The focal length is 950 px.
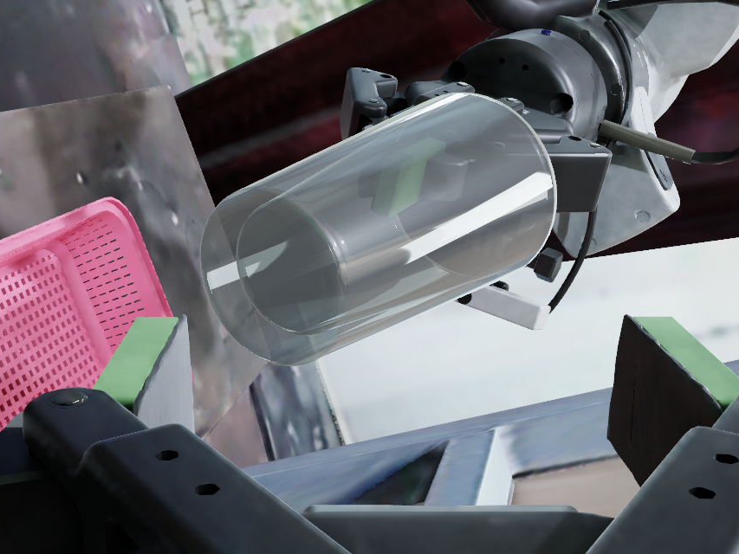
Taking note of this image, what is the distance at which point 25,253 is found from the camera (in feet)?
1.845

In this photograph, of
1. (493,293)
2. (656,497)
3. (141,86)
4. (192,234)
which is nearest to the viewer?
(656,497)

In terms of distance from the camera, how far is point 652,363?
0.495 ft

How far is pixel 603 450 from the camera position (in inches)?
35.44

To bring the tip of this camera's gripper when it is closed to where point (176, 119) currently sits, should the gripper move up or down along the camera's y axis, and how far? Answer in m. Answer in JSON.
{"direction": "up", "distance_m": 0.155}

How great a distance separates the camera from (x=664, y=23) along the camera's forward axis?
517 millimetres

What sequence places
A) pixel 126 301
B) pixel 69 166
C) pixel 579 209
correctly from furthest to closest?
pixel 69 166
pixel 126 301
pixel 579 209

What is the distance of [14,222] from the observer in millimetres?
573

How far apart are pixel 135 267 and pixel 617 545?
551 mm

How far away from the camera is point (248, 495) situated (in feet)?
0.292

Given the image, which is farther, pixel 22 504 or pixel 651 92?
pixel 651 92

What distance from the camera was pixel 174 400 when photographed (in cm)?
15.0

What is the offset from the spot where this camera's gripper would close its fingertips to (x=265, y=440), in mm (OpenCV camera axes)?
(-223, 326, 1817)

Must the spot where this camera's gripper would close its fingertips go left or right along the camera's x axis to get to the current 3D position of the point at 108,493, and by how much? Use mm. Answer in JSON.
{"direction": "left", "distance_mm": 32}

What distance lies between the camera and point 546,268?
49.5 cm

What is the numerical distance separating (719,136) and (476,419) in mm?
350

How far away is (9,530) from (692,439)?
0.265 ft

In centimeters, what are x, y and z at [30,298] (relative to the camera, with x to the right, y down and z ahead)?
(-20.1, 1.3, 56.1)

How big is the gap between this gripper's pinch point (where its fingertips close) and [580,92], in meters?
0.304

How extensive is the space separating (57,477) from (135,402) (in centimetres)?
1.9

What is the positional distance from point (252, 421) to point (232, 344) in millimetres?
1185

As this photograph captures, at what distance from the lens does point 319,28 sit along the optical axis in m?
0.932

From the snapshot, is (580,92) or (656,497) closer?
(656,497)

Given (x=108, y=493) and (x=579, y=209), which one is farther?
(x=579, y=209)

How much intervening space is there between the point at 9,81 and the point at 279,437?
0.949m

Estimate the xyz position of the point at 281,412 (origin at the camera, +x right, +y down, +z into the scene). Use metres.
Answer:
(-0.195, 0.299, 2.103)

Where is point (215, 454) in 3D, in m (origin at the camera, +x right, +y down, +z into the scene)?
(-0.016, 0.018, 0.097)
